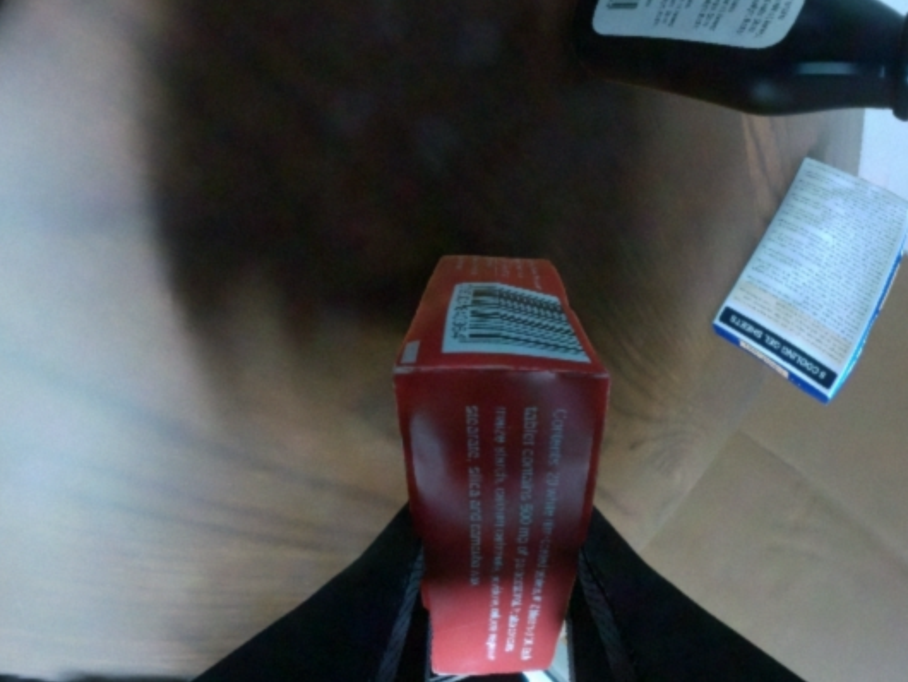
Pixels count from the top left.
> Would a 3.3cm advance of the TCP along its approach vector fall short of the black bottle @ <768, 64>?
nope
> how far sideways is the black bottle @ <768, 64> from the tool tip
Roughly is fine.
Close to 2in to the right.
